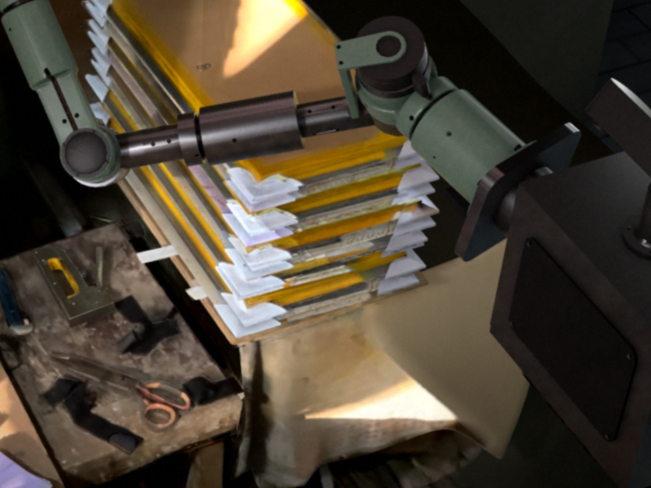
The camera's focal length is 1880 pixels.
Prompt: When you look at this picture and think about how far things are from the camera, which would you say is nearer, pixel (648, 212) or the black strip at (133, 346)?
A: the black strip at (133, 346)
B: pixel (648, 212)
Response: B

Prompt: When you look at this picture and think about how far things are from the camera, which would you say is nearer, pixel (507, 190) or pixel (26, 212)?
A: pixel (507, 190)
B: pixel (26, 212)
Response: A

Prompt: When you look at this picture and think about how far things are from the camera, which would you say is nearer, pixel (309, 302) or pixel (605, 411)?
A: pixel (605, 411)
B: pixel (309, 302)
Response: A

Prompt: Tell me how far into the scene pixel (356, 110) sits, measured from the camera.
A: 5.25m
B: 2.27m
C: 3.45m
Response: B

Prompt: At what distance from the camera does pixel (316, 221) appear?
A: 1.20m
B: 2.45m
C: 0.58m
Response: B

